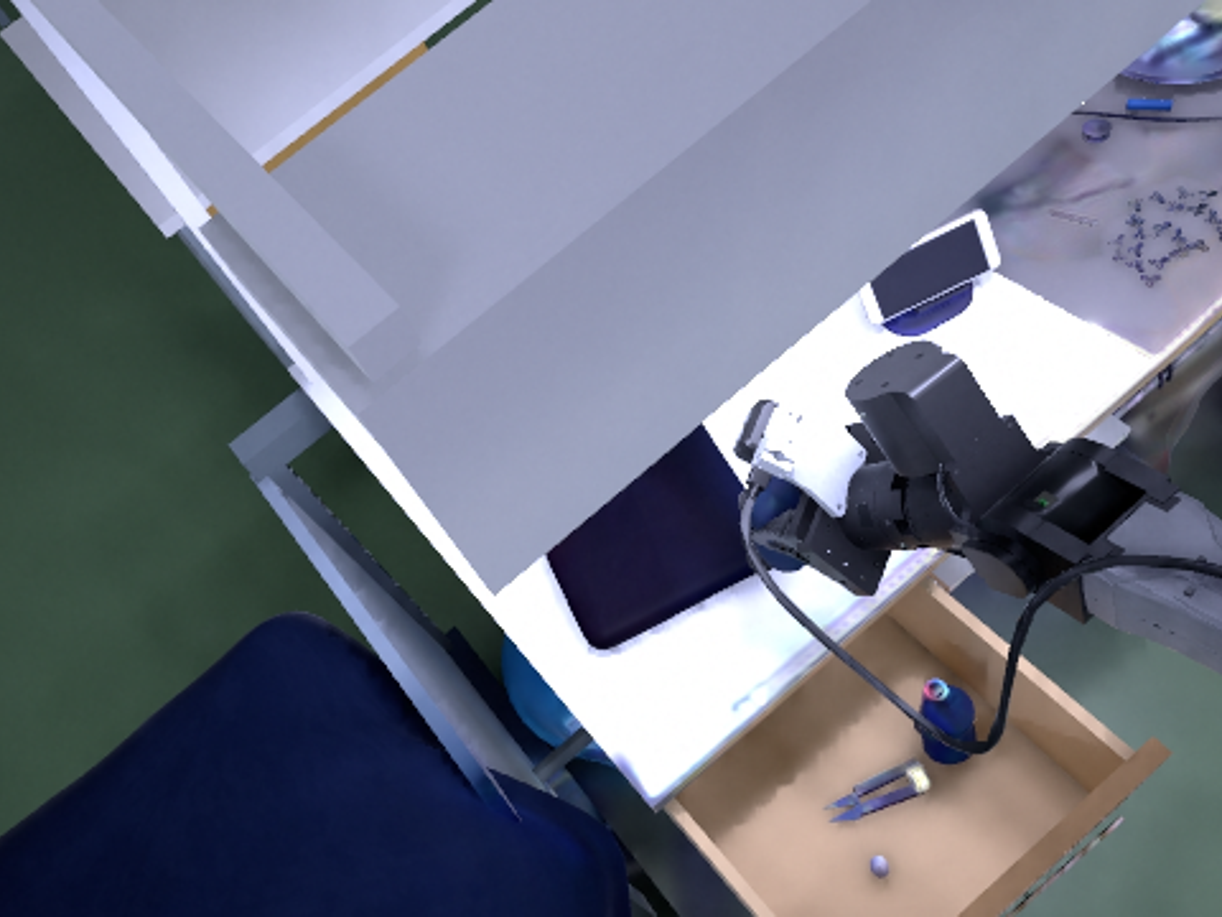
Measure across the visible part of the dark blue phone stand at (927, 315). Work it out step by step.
True size ≈ 7.6 cm
Opposite edges: (892, 333), (971, 295)
Apparent size = √((971 - 892)² + (333 - 295)²) = 88 px
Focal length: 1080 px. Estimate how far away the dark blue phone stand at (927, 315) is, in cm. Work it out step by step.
Depth = focal length · true size / apparent size = 1080 · 7.6 / 88 = 93.3 cm
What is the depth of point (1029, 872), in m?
0.766
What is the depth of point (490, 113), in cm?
38.3
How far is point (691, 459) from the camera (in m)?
0.940
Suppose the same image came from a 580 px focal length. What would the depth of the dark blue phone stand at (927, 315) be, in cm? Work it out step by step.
Depth = focal length · true size / apparent size = 580 · 7.6 / 88 = 50.1 cm
